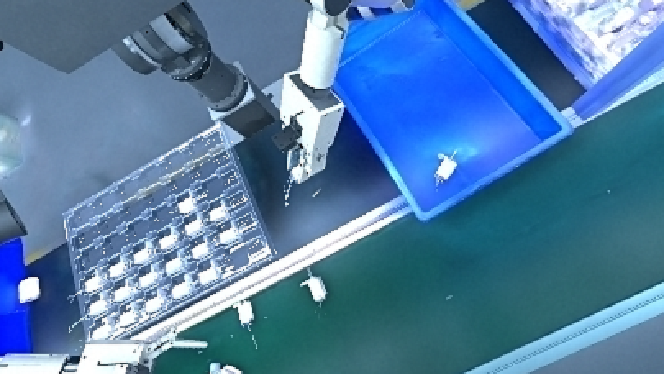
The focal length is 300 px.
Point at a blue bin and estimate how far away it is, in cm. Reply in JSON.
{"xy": [438, 54], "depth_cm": 67.3}
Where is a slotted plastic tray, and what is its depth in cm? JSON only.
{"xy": [118, 210], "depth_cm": 75.2}
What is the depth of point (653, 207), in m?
0.53
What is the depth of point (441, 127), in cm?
63.3
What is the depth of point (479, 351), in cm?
53.9
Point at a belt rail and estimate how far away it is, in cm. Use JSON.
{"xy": [215, 307], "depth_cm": 65.7}
